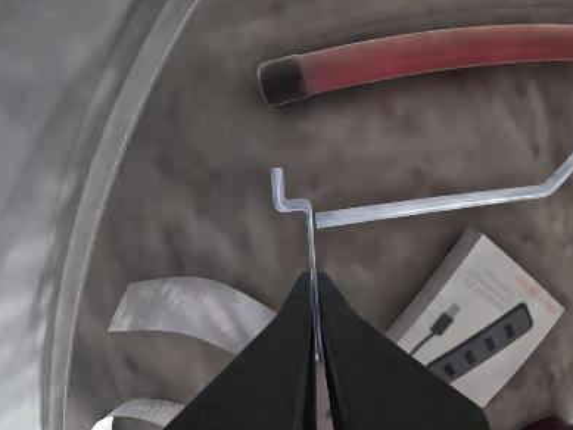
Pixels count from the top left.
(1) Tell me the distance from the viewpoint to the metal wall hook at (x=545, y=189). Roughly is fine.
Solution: about 10 cm
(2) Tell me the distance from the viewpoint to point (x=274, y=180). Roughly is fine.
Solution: about 9 cm
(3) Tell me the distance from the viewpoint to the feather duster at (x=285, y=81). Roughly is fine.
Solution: about 11 cm
